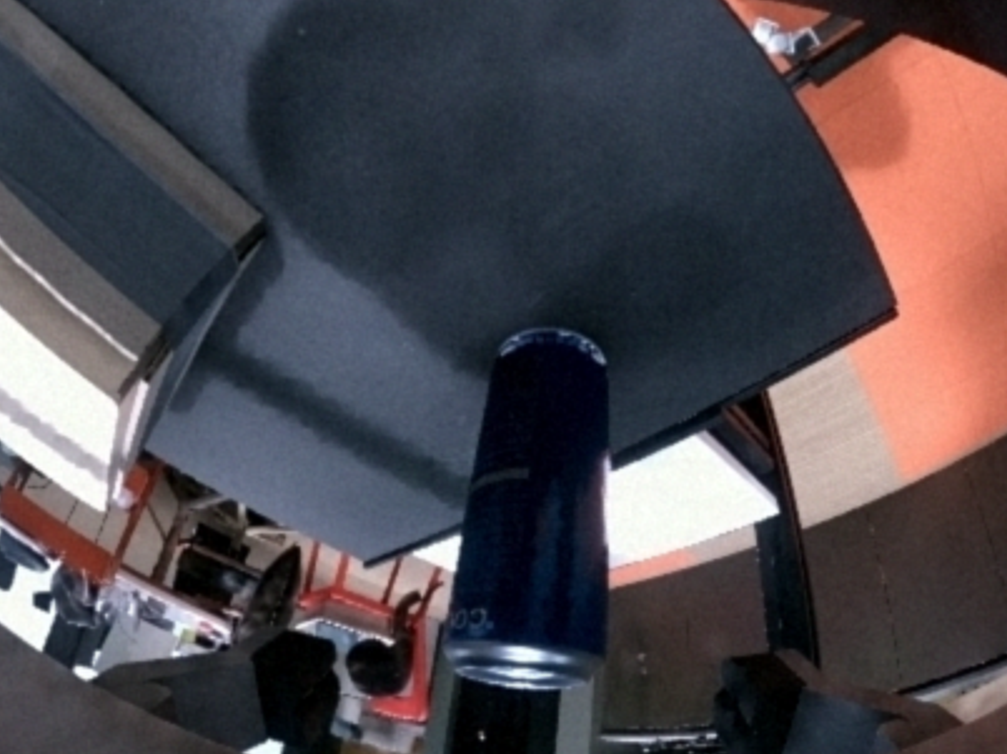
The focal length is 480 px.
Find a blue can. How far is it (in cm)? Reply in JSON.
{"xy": [542, 564], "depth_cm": 13.3}
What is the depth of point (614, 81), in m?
0.121
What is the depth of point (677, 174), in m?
0.143
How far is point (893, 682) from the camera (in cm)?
113.6
